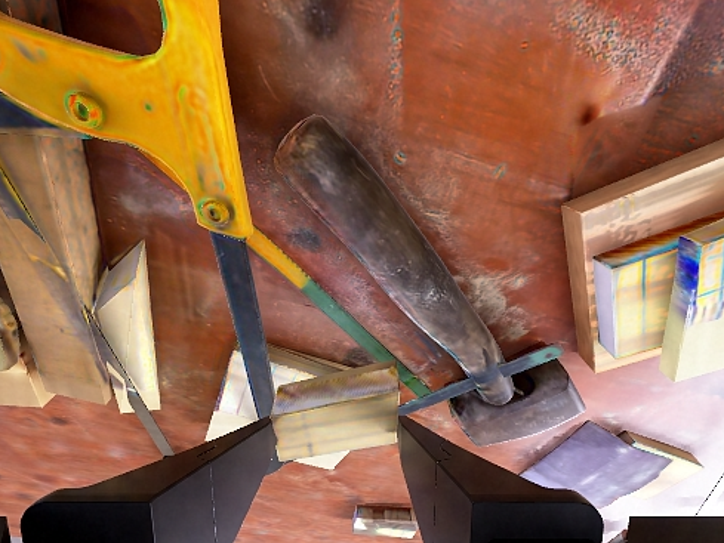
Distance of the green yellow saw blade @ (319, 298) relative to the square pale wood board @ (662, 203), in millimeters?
203 millimeters
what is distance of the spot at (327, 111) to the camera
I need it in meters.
0.153 meters
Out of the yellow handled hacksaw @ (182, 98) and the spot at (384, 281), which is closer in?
the yellow handled hacksaw @ (182, 98)
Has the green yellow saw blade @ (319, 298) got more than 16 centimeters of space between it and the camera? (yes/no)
yes
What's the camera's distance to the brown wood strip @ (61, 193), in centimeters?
15.0 centimeters
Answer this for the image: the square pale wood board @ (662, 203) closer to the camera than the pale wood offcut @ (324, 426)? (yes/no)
no
